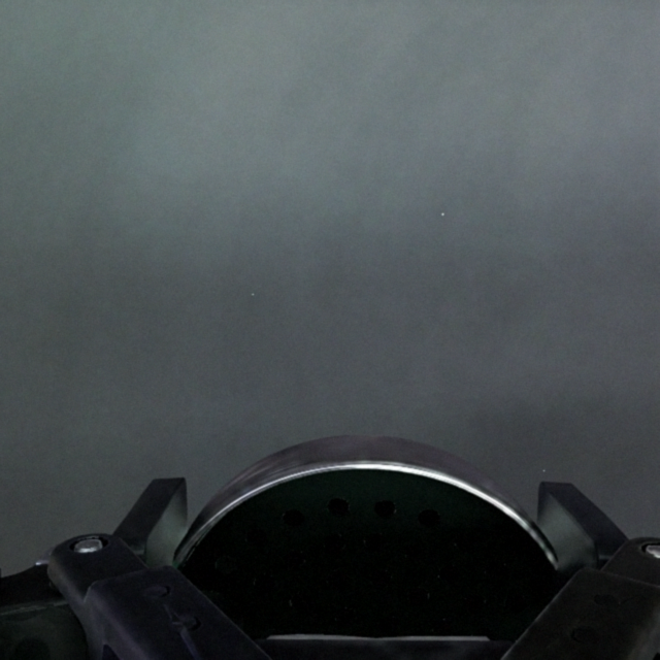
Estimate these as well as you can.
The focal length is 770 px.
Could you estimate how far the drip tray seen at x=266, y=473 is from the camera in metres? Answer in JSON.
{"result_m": 0.148}
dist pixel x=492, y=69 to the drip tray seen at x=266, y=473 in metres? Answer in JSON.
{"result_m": 0.158}
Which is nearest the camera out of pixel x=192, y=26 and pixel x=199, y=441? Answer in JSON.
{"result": "pixel x=192, y=26"}
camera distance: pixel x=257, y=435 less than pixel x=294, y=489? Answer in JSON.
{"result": false}
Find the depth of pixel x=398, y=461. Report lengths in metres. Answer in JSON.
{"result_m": 0.144}
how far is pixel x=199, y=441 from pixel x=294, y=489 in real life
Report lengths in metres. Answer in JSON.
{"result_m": 0.137}
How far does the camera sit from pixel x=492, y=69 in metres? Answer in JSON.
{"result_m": 0.243}
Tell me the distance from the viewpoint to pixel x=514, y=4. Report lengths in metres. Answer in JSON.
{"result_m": 0.237}
